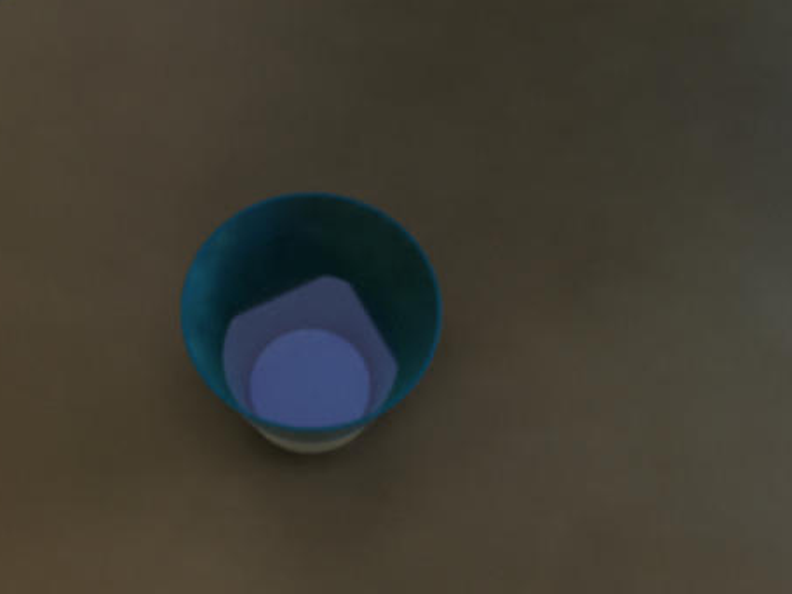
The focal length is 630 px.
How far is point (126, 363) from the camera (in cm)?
26.7
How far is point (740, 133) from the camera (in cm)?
31.2
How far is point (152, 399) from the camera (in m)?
0.261
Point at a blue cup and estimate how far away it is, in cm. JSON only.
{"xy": [282, 326], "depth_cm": 22.8}
